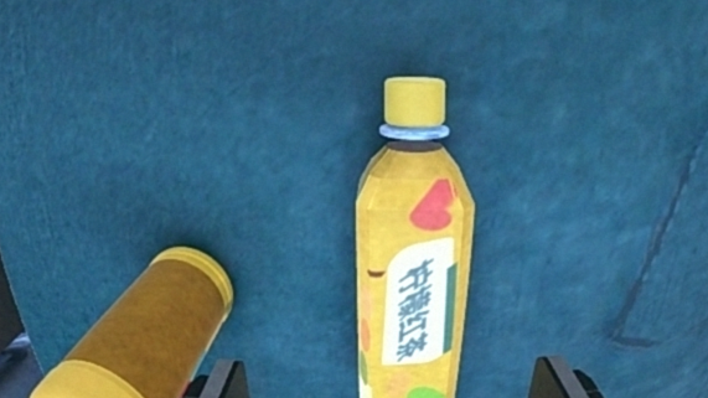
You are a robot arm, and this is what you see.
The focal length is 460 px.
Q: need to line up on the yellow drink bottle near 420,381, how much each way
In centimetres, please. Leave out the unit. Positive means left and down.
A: [-2.2, 7.6]
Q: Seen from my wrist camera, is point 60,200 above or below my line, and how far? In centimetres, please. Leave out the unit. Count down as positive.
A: -0.7
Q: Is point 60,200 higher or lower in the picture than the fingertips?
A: higher
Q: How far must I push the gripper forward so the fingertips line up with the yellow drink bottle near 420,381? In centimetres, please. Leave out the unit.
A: 9.1
